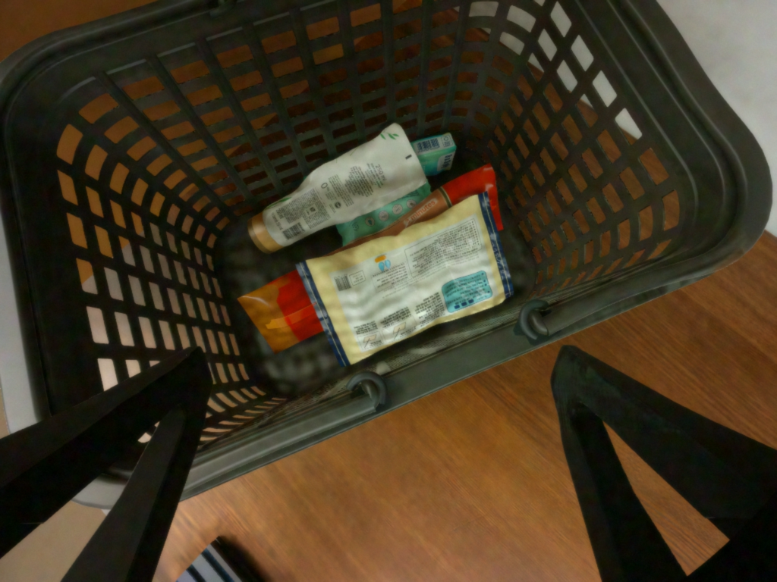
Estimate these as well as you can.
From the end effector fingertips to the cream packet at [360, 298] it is 288mm.
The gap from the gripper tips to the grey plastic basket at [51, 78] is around 311mm.
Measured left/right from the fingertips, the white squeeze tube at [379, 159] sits 9mm left.
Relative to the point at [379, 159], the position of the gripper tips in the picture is lower.
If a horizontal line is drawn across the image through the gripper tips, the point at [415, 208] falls above it.
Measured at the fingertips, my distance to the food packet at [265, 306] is 302mm.
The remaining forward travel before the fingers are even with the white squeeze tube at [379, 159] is 343mm.
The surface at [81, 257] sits 253mm from the gripper's fingertips.
